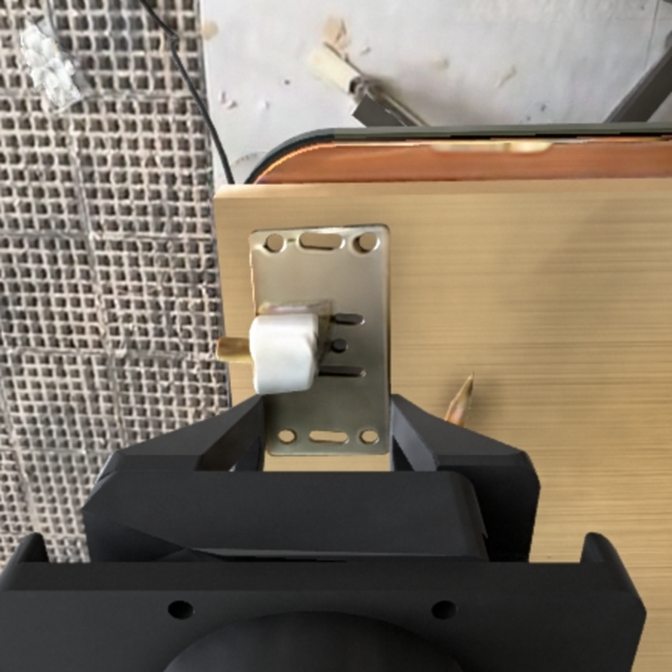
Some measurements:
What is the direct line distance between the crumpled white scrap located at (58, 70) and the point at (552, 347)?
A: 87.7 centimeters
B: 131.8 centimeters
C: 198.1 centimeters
A
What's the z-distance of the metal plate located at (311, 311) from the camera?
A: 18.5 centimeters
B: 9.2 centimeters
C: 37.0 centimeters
A
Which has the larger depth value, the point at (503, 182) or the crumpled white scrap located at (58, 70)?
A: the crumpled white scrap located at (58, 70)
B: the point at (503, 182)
A
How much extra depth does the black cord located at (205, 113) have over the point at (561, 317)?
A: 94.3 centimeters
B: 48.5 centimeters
B
